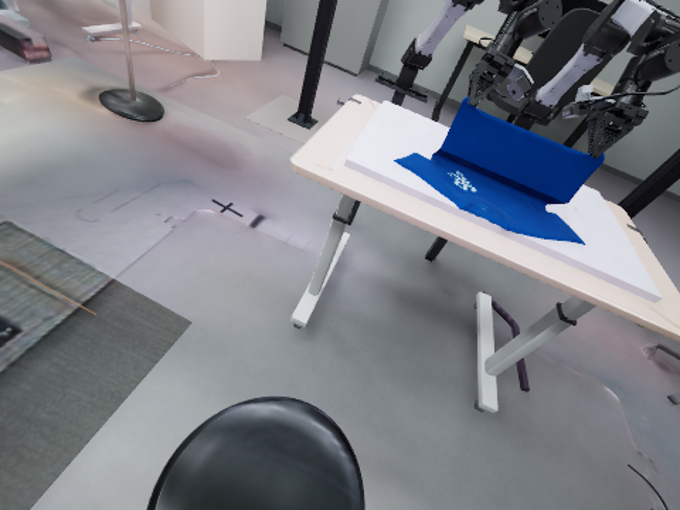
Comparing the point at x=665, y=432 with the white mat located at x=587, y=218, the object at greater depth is the point at x=665, y=432.
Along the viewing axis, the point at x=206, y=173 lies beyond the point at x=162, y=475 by 117.9 cm.
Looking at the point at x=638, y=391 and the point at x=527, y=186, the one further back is the point at x=638, y=391.
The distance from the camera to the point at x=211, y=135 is 190.6 cm.
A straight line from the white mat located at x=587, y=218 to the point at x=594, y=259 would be 21.6 cm long.
